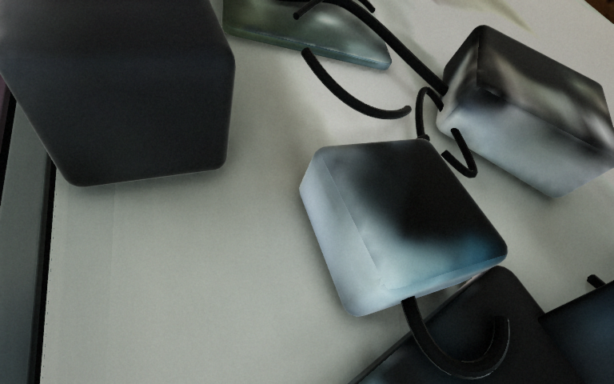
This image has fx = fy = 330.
How far away from the viewer does the spot at pixel (173, 86) sit? Answer in cm. Roughly is fine.
approx. 11 centimetres
Let me know the depth of the spot at pixel (189, 269). Answer in cm. Roughly is fine.
approx. 13 centimetres
Compare the depth of the spot at pixel (596, 382) and the spot at pixel (532, 83); which is closer to the camera?
the spot at pixel (596, 382)
distance camera the spot at pixel (28, 287)
Answer in cm. Roughly is fine.
approx. 23 centimetres
distance from the spot at pixel (596, 382) to the spot at pixel (408, 370)? Answer in cm. Roughly is fine.
approx. 9 centimetres
The spot at pixel (139, 51) vs the spot at pixel (408, 370), which is nearer the lens?
the spot at pixel (139, 51)
I'm wondering how far the spot at pixel (28, 287) is from the spot at pixel (189, 269). Answer in cm. Roughly is fine.
approx. 18 centimetres
